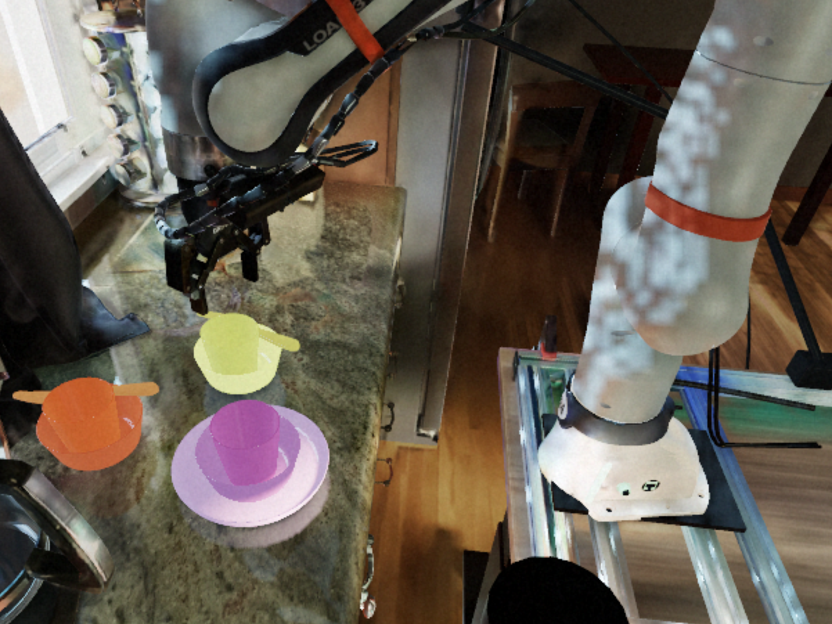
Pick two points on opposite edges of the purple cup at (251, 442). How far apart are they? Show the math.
Actual size ≈ 7.0 cm
Edges: (213, 442), (278, 442)
Apparent size = 278 − 213 = 65 px
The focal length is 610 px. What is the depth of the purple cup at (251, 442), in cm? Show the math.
Distance from the camera = focal length × actual size / apparent size = 610 × 7.0 / 65 = 65.7 cm
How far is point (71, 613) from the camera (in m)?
0.59
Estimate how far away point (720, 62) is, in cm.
49.9
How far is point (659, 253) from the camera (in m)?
0.56
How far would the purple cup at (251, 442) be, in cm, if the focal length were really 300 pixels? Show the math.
Distance from the camera = focal length × actual size / apparent size = 300 × 7.0 / 65 = 32.3 cm
